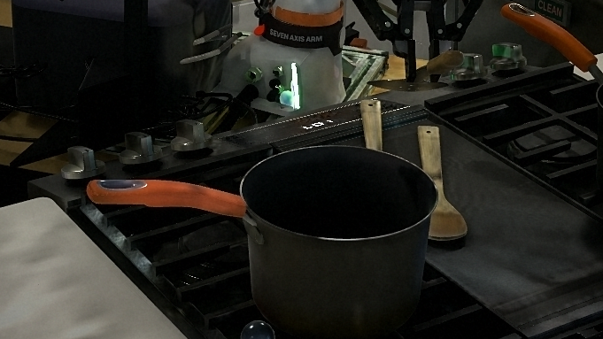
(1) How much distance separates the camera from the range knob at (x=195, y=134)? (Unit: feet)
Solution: 5.9
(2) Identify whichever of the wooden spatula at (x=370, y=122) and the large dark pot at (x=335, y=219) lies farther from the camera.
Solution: wooden spatula
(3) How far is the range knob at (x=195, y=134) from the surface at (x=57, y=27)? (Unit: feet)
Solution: 1.6
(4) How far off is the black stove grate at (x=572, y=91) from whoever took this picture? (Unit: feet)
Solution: 6.3
